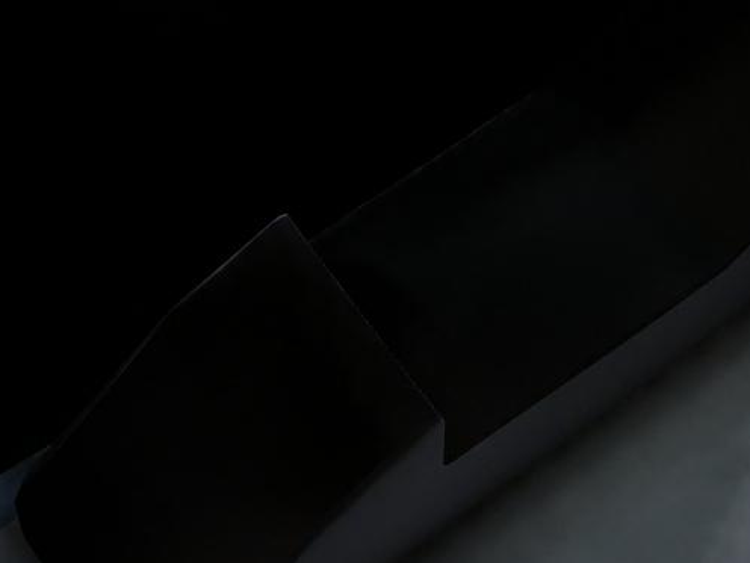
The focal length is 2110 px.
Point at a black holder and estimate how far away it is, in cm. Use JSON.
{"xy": [549, 262], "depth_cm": 34.0}
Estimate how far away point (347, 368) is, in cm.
30.6
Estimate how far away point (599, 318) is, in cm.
33.6
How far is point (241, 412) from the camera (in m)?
0.311
